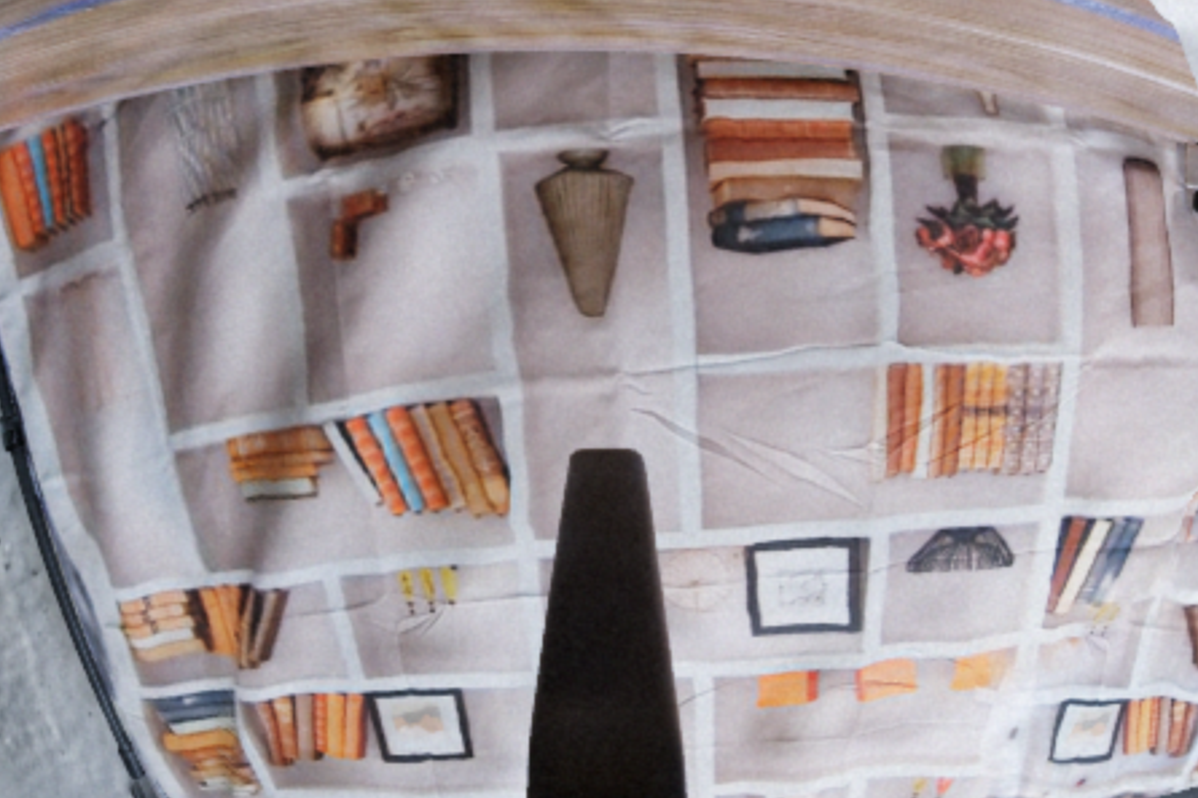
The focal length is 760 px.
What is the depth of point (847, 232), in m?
0.59
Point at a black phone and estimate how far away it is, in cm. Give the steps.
Location: (581, 710)
Edge pixels: (529, 742), (682, 742)
Apparent size = 682 − 529 = 153 px
Physical size ≈ 1.1 cm
Depth = focal length × physical size ÷ apparent size = 760 × 1.1 ÷ 153 = 5.5 cm
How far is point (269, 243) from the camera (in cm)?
59.3
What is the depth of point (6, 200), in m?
0.55
